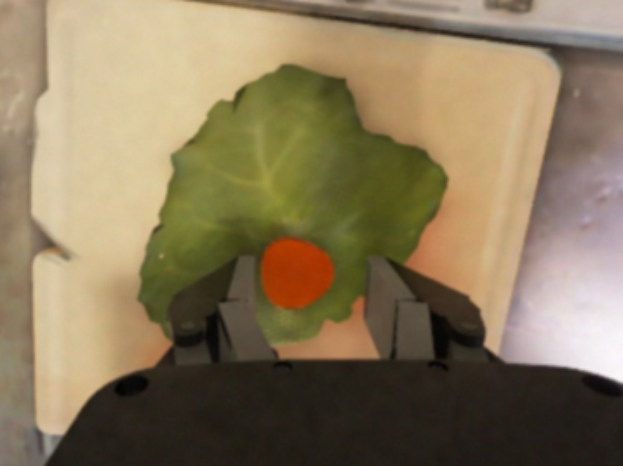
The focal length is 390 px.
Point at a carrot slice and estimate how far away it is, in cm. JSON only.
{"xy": [291, 261], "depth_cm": 16.3}
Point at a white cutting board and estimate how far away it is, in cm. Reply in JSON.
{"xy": [119, 75], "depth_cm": 15.6}
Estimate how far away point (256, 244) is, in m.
0.166
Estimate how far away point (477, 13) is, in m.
0.149
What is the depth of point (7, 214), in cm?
17.5
